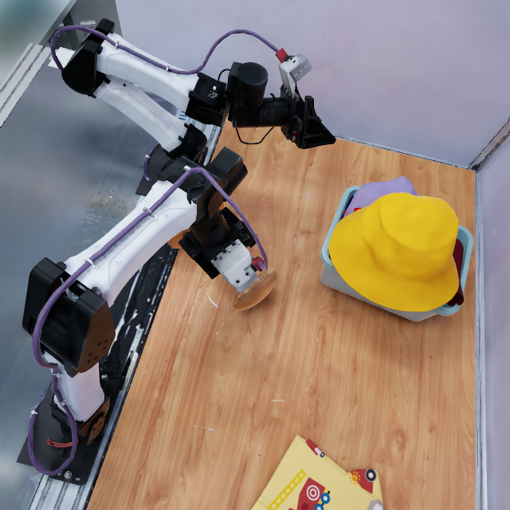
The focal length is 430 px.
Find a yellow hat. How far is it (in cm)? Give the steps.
Position in the image: (402, 255)
Edge pixels: (329, 252), (453, 252)
Apparent size = 453 − 329 = 124 px
True size ≈ 21.8 cm
Distance = focal length × true size ÷ apparent size = 430 × 21.8 ÷ 124 = 75.6 cm
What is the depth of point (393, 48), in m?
1.016
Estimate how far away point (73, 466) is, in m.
0.783
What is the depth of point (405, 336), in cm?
95.8
